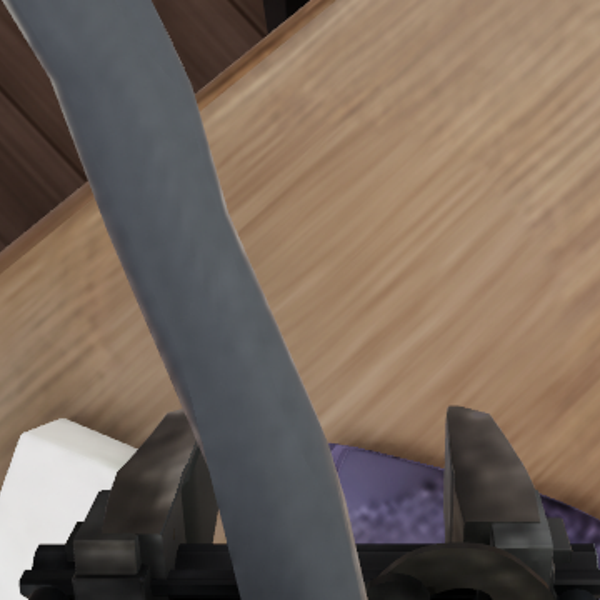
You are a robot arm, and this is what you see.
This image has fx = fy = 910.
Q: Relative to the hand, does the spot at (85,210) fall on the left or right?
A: left
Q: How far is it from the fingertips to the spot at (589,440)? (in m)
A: 0.109
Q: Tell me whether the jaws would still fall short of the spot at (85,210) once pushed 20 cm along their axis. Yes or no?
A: no
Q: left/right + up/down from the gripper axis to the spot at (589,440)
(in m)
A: right: 0.075, down: 0.040
